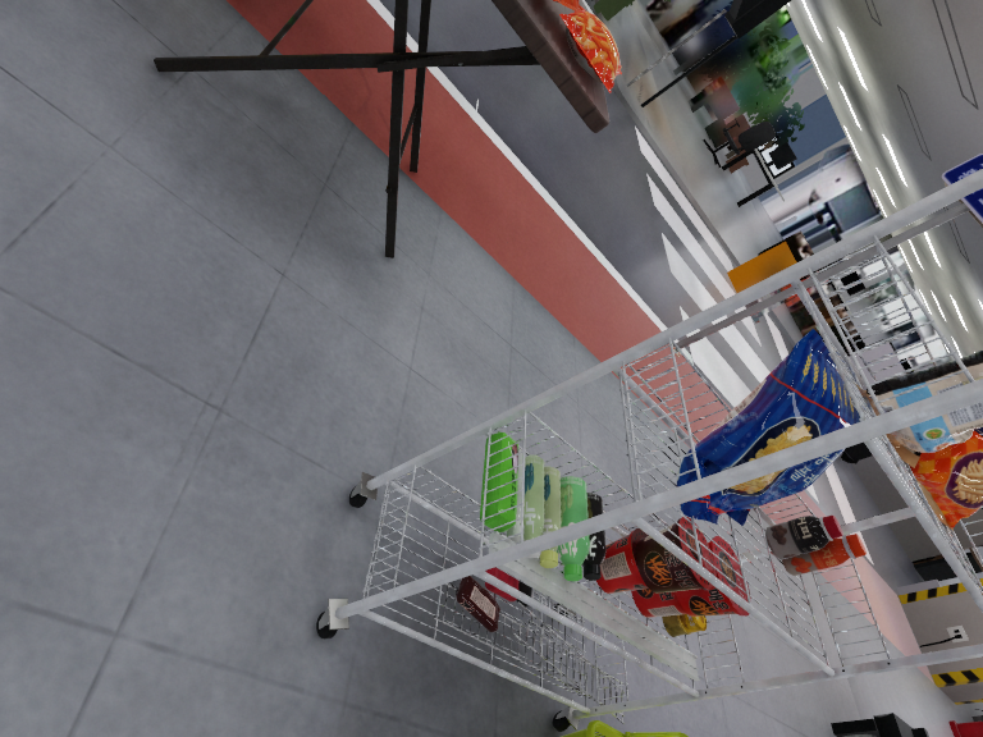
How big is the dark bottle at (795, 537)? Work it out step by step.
True size: about 12.6 cm
Endpoints: (768, 545), (839, 524)
Size in the image = sqrt((839 - 768)^2 + (545 - 524)^2) = 74 px
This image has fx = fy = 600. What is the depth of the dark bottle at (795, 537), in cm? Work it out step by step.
Depth = focal length * true size / size in the image = 600 * 12.6 / 74 = 102.2 cm
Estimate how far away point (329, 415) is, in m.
1.266
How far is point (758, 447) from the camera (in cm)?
77.9
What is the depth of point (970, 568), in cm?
101.3
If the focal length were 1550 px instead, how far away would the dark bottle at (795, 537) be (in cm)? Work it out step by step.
Depth = focal length * true size / size in the image = 1550 * 12.6 / 74 = 263.9 cm
